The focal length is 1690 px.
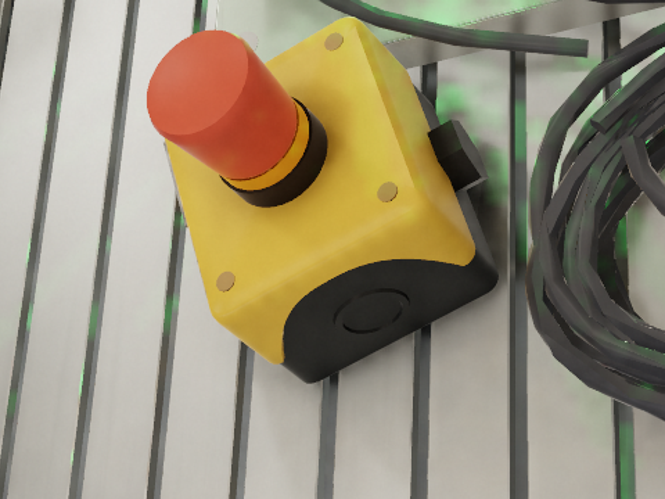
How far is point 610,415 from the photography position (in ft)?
1.490

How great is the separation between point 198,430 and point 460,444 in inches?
3.52

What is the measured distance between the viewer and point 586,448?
45.3 centimetres

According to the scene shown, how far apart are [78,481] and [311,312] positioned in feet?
0.378

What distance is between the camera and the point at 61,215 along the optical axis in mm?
584

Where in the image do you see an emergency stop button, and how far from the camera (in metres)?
[291, 254], 0.457 metres

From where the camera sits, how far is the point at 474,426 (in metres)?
0.472

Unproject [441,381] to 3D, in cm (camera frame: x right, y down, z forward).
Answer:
(3.1, 3.8, 48.3)

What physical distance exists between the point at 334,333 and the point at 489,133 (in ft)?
0.266

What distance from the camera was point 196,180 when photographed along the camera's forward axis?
0.484 m

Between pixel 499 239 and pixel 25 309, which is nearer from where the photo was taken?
pixel 499 239

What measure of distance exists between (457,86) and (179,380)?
0.415 feet

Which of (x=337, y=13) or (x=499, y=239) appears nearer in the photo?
(x=499, y=239)

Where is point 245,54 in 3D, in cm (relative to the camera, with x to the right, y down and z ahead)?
(-2.2, -5.0, 43.3)

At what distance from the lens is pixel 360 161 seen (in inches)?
18.04

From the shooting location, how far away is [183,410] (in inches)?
20.60

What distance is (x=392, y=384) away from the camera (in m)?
0.491

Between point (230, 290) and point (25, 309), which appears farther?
point (25, 309)
